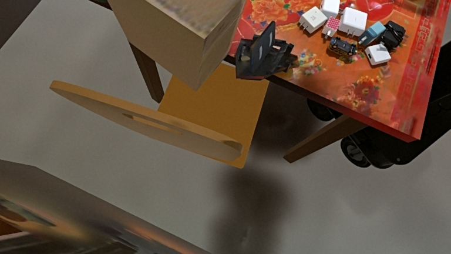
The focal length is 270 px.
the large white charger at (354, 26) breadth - 6.2 centimetres
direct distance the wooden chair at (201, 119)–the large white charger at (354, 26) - 52.6 centimetres
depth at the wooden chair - 93.0 centimetres
